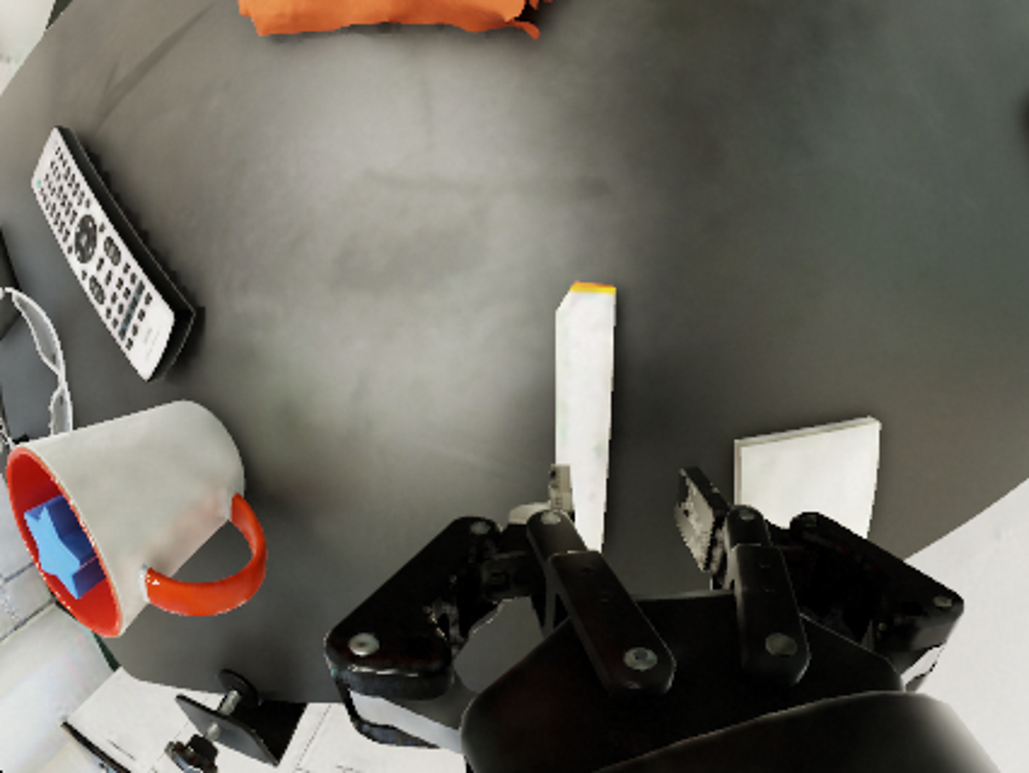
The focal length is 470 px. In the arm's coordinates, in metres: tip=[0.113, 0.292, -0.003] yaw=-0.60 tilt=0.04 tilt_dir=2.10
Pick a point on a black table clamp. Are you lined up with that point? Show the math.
Black table clamp: pixel (274, 735)
Going straight down, the gripper lands at: (613, 450)
Offset right in the picture ≈ -0.246 m
Offset up in the picture ≈ -0.275 m
Picture right, in the arm's axes = (cos(yaw), sin(yaw)) = (cos(-0.60), sin(-0.60)) = (0.825, -0.565)
Picture up, in the arm's axes = (-sin(yaw), cos(yaw)) = (0.565, 0.825)
Move = offset right · picture right + offset up · picture up = -0.246 · (0.825, -0.565) + (-0.275) · (0.565, 0.825) = (-0.358, -0.088) m
Target = tip + move = (0.113, 0.292) + (-0.358, -0.088) = (-0.245, 0.204) m
Distance to move = √((-0.358)² + (-0.088)²) = 0.369 m
Lined up (within 0.02 m)? 0.369 ≥ 0.02, so no
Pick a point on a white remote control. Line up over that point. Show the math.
White remote control: pixel (121, 271)
Going straight down, the gripper lands at: (613, 450)
Offset right in the picture ≈ -0.258 m
Offset up in the picture ≈ 0.085 m
Picture right, in the arm's axes = (cos(yaw), sin(yaw)) = (cos(-0.60), sin(-0.60)) = (0.825, -0.565)
Picture up, in the arm's axes = (-sin(yaw), cos(yaw)) = (0.565, 0.825)
Move = offset right · picture right + offset up · picture up = -0.258 · (0.825, -0.565) + 0.085 · (0.565, 0.825) = (-0.165, 0.216) m
Target = tip + move = (0.113, 0.292) + (-0.165, 0.216) = (-0.052, 0.508) m
Distance to move = √((-0.165)² + 0.216²) = 0.272 m
Lined up before the move (within 0.02 m)? 0.272 ≥ 0.02, so no
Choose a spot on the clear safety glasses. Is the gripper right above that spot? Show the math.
Clear safety glasses: pixel (37, 322)
Going straight down, the gripper lands at: (613, 450)
Offset right in the picture ≈ -0.406 m
Offset up in the picture ≈ 0.058 m
Picture right, in the arm's axes = (cos(yaw), sin(yaw)) = (cos(-0.60), sin(-0.60)) = (0.825, -0.565)
Picture up, in the arm's axes = (-sin(yaw), cos(yaw)) = (0.565, 0.825)
Move = offset right · picture right + offset up · picture up = -0.406 · (0.825, -0.565) + 0.058 · (0.565, 0.825) = (-0.302, 0.277) m
Target = tip + move = (0.113, 0.292) + (-0.302, 0.277) = (-0.189, 0.569) m
Distance to move = √((-0.302)² + 0.277²) = 0.410 m
Lined up (within 0.02 m)? 0.410 ≥ 0.02, so no
